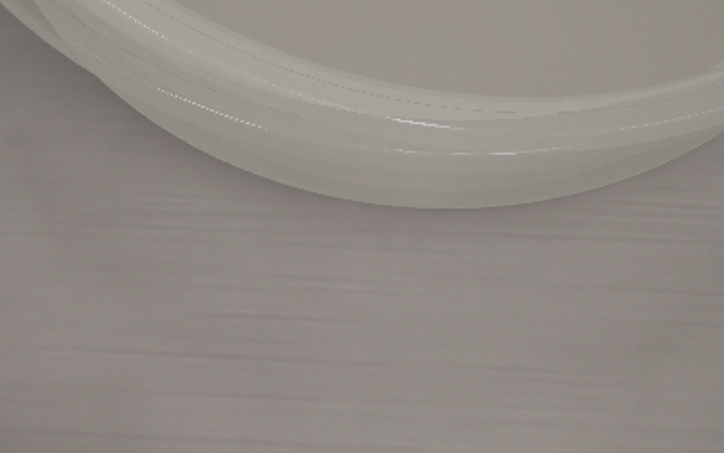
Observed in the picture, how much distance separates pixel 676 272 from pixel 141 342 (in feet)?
0.395

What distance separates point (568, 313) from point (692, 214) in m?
0.039

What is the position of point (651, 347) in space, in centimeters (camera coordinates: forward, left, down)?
(39.7, -6.3, 2.7)

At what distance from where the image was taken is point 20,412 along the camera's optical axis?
38.9cm

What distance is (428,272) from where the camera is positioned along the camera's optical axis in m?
0.405

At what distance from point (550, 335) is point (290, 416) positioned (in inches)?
2.37

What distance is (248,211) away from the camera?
411 millimetres

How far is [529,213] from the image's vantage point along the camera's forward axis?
412 millimetres

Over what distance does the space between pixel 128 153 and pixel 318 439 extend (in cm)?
8.3

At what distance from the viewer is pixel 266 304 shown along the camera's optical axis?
1.314 ft

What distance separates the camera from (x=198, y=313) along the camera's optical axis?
399mm

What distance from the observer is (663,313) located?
40.1 centimetres

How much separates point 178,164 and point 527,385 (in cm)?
9.5

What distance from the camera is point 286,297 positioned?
0.401 metres

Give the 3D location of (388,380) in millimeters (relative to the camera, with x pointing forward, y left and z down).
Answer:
(393, -6, 33)

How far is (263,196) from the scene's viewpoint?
413mm

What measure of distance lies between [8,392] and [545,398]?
0.116 m

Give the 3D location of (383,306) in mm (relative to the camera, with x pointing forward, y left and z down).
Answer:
(401, -5, 18)

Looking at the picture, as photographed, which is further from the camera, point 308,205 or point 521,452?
point 308,205

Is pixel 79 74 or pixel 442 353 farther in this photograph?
pixel 79 74

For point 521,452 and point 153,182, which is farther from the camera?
point 153,182
